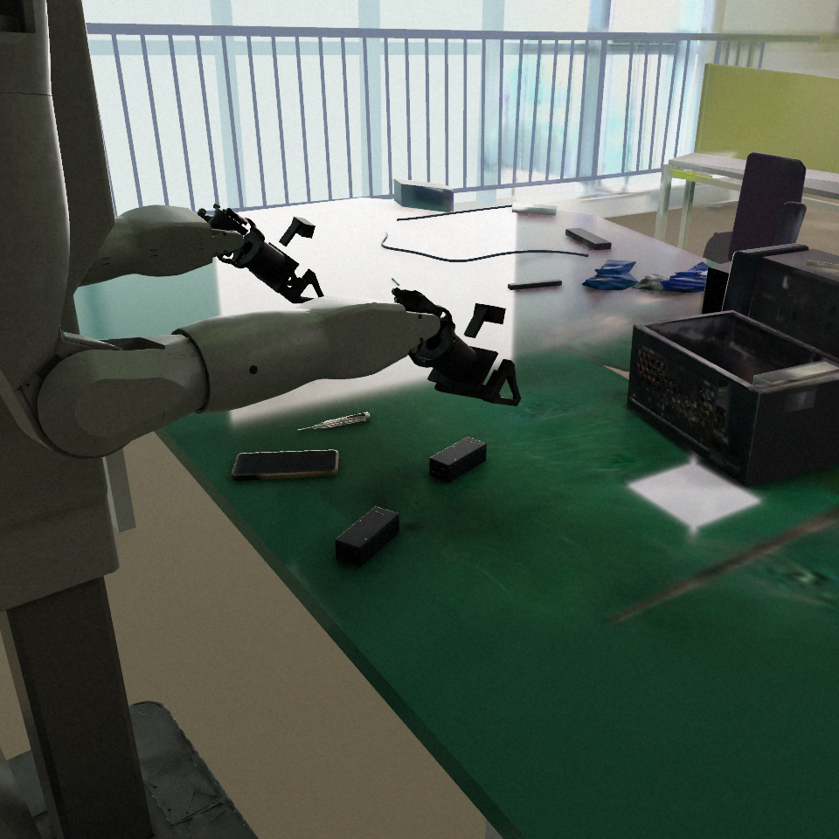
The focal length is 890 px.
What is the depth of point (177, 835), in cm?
143.2
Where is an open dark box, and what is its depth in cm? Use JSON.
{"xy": [761, 427], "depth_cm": 144.7}
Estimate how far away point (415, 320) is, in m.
1.134
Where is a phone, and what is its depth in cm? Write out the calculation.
Position in the image: (256, 466)
Opposite edges: (233, 467), (338, 463)
Span in pixels = √((338 − 233)² + (467 − 463)²) = 105 px
Real span ≈ 16.9 cm
Depth = focal length × real span ÷ span in pixels = 890 × 16.9 ÷ 105 = 143.2 cm
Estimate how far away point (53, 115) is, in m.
0.797
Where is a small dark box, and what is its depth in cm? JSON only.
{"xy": [364, 553], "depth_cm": 124.0}
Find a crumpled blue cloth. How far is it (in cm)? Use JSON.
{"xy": [622, 278], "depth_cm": 249.4}
